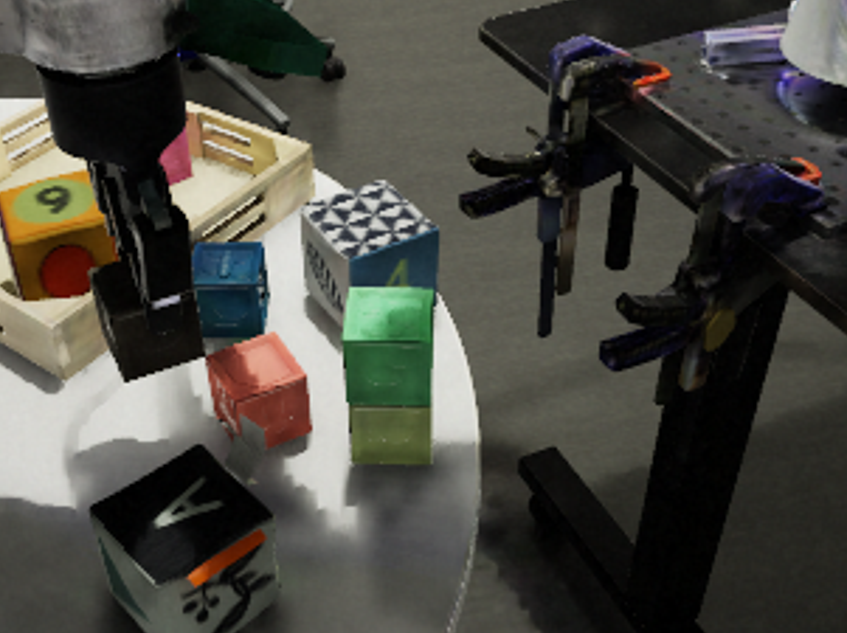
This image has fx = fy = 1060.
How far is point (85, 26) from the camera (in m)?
0.50
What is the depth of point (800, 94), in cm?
91.1
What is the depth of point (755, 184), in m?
0.74
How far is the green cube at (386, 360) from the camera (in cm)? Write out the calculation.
True size ≈ 7.5 cm
Edges: (386, 286), (386, 404)
Size in the image = 404 - 286 = 118 px
Depth = focal length * true size / size in the image = 1060 * 7.5 / 118 = 67.4 cm
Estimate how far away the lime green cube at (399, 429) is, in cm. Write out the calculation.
True size ≈ 5.4 cm
Edges: (349, 429), (433, 429)
Size in the image = 433 - 349 = 84 px
Depth = focal length * true size / size in the image = 1060 * 5.4 / 84 = 68.1 cm
